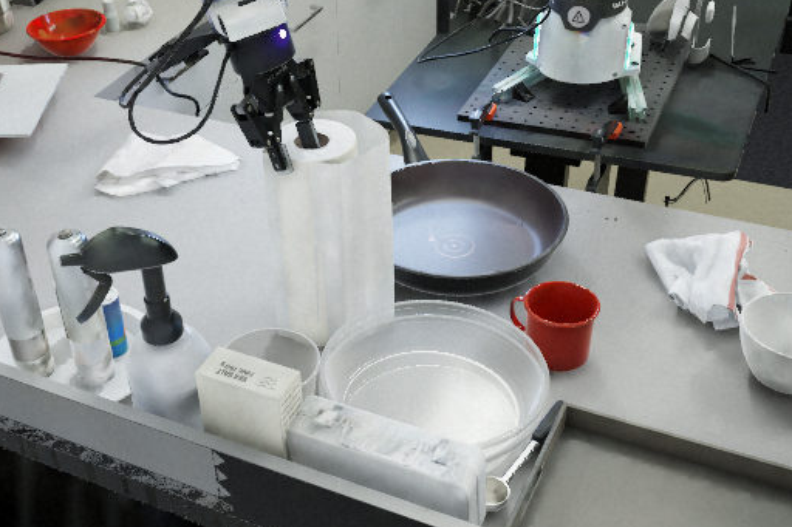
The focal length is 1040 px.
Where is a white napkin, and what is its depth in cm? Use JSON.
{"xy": [136, 163], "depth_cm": 175.0}
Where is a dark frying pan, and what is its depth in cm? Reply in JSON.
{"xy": [467, 229], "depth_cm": 155.3}
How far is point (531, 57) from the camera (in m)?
1.772
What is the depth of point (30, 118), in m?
1.853
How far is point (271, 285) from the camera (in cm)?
148.4
